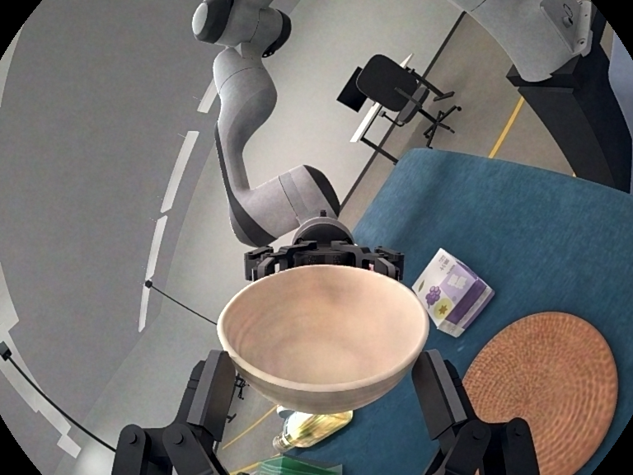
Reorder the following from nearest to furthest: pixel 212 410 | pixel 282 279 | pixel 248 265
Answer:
1. pixel 212 410
2. pixel 282 279
3. pixel 248 265

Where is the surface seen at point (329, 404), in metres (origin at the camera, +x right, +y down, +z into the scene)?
(0.005, 0.069, 0.087)

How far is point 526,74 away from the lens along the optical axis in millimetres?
227

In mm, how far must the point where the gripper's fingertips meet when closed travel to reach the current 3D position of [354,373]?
56

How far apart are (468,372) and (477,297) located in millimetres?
77

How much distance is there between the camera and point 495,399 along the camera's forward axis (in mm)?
142

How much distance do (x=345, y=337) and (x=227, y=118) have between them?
400 millimetres

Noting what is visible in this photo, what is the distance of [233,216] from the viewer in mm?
384

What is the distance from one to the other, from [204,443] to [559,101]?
51.2 centimetres

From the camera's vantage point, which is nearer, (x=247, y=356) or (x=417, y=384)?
(x=417, y=384)

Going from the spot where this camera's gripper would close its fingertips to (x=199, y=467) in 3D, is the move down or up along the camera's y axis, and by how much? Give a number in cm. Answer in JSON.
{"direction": "down", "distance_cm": 1.8}

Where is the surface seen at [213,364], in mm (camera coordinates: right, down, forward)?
(-42, 51, 87)

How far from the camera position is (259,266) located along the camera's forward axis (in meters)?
0.176

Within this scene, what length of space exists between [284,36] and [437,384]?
598 millimetres

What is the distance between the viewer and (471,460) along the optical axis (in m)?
0.046

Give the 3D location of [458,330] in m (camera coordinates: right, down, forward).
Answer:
(0.155, 0.101, 0.230)

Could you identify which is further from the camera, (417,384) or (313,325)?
(313,325)

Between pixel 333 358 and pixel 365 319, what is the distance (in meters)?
0.038

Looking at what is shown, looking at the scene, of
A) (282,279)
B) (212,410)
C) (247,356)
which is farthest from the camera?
(282,279)

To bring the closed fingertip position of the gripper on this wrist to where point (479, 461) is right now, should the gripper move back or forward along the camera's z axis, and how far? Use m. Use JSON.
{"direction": "back", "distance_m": 0.061}

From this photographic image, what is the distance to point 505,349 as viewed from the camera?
0.163 metres

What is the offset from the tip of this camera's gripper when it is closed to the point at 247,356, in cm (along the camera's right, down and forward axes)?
(-4.6, 1.9, 3.1)

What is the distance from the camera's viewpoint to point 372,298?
177 mm

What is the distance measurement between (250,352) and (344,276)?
8.9 cm

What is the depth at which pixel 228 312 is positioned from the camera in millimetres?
133

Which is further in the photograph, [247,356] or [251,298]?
[251,298]

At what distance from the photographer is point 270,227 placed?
1.284ft
